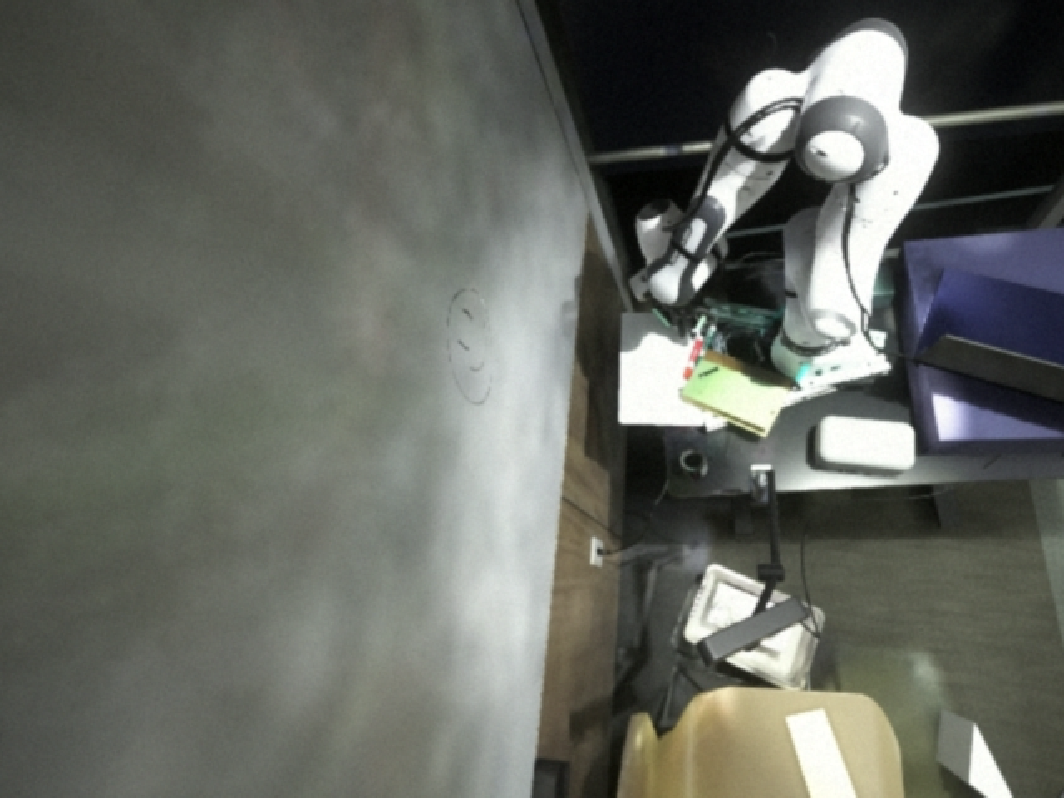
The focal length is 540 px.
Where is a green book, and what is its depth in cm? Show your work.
Pixel: (745, 399)
Endpoints: (693, 371), (780, 408)
Span in the image = √((780 - 693)² + (408 - 371)²) = 95 px
Real span ≈ 21.9 cm
Distance = focal length × real span / span in the image = 540 × 21.9 / 95 = 124.5 cm
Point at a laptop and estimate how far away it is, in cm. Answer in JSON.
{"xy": [1023, 359], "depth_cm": 87.9}
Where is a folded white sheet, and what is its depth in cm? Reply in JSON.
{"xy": [960, 742], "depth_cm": 161.3}
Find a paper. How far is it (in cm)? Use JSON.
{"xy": [832, 778], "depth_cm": 117.1}
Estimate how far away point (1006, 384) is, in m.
1.074
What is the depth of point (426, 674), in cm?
77.8
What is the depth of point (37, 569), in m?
0.342
